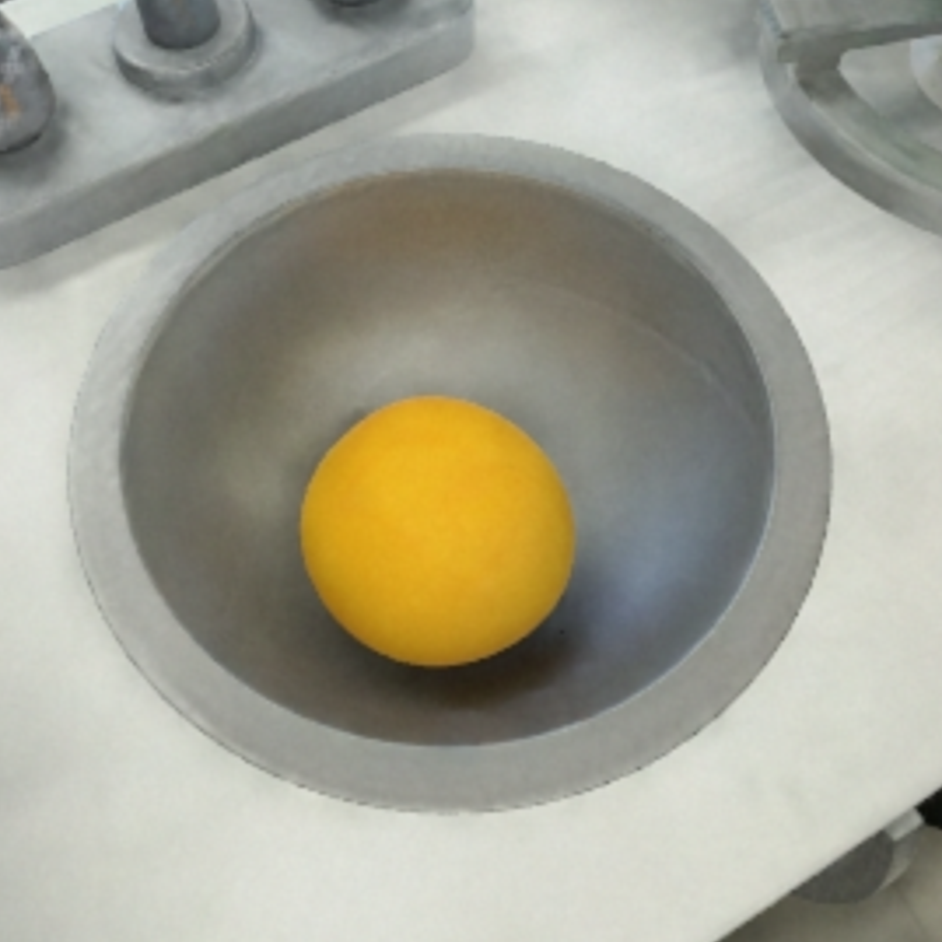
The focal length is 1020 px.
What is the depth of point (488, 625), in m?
0.22
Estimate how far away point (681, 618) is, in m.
0.22
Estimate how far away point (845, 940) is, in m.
0.94
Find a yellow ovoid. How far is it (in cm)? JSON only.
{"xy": [449, 520], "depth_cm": 21.4}
